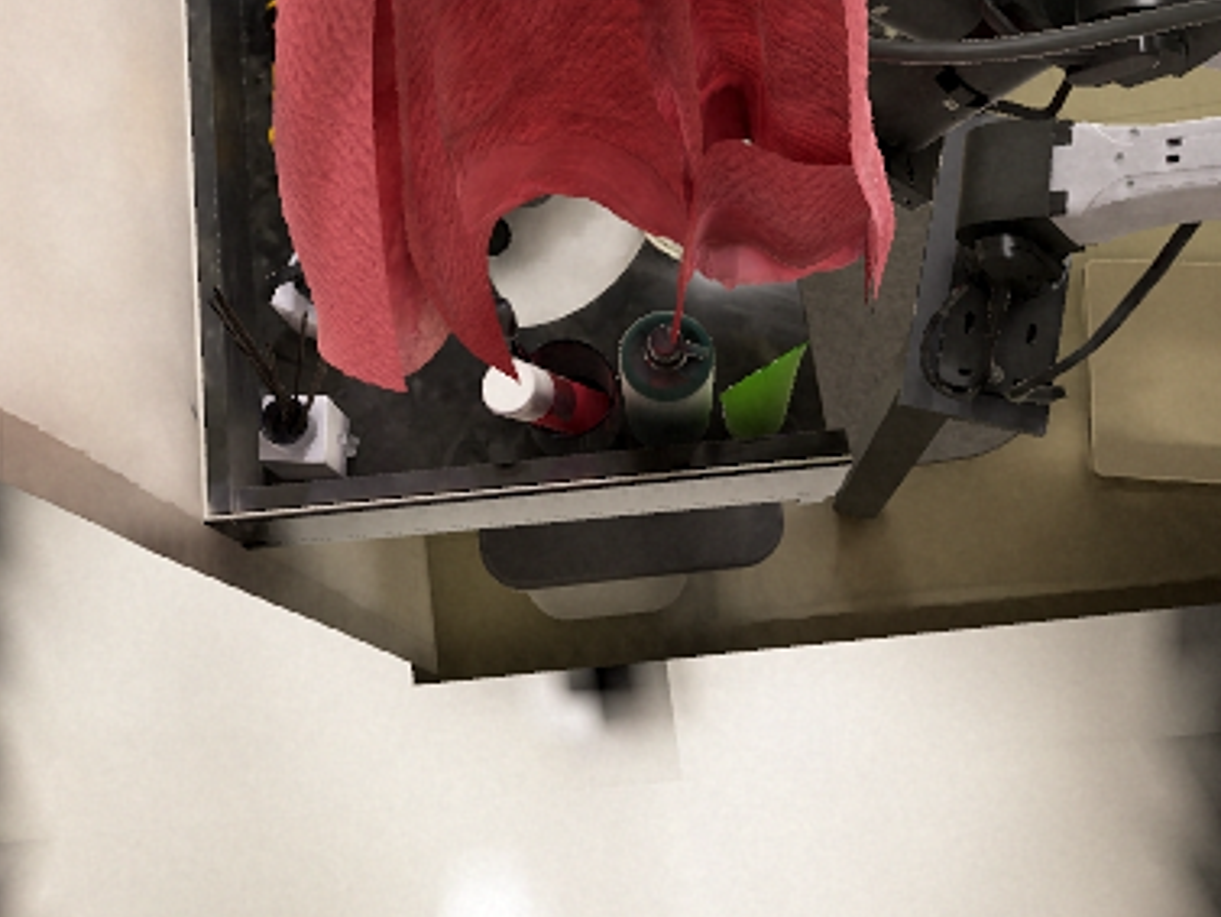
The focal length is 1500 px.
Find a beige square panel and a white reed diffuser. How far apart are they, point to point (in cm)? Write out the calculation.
Beige square panel: pixel (1164, 383), depth ~ 183.5 cm
White reed diffuser: pixel (283, 448), depth ~ 100.4 cm
Gap across the image ~ 101.3 cm
Depth gap = 183.5 - 100.4 = 83.1 cm
Straight-line distance = sqrt(gap across the image**2 + depth gap**2) = sqrt(101.3**2 + 83.1**2) = 131.0 cm
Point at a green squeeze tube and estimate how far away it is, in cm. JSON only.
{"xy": [756, 406], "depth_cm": 94.6}
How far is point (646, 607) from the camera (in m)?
1.828
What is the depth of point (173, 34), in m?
1.082
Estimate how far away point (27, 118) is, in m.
0.771
